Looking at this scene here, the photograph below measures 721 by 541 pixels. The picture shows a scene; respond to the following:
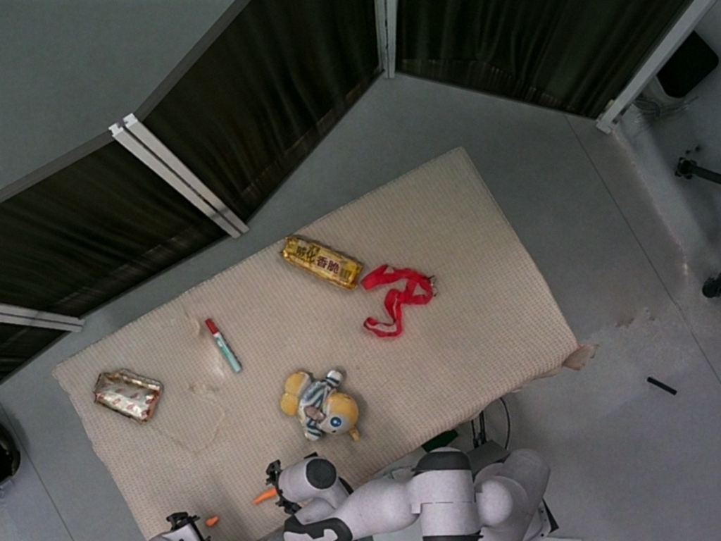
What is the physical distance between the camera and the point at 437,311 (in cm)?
334.7

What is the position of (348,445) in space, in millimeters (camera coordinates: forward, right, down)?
(3328, -31, 435)

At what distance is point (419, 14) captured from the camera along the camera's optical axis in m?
3.39

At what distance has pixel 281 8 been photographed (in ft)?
8.71

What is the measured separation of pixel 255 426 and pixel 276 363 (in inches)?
6.52

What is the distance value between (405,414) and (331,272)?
39.9cm

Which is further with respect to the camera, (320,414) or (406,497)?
(320,414)

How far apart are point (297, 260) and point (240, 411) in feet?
1.32

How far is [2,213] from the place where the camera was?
8.228 feet

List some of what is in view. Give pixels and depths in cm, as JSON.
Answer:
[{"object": "yellow plush toy", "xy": [324, 405], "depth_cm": 325.2}, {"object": "red lanyard ribbon", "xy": [416, 277], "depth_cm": 334.9}, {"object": "shiny package", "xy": [119, 394], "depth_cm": 333.0}, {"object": "yellow snack package", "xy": [330, 267], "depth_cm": 333.7}]

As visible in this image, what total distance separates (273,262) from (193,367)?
1.083 ft

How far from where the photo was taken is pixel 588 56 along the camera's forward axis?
3378 millimetres

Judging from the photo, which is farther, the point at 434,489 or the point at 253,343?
the point at 253,343

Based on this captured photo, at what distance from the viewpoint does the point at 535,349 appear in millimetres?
3332

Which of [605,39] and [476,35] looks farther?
[476,35]

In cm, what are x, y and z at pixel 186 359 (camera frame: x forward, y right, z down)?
(335.7, -43.7, 22.3)

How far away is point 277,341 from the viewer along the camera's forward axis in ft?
11.00

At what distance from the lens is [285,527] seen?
292.7 centimetres
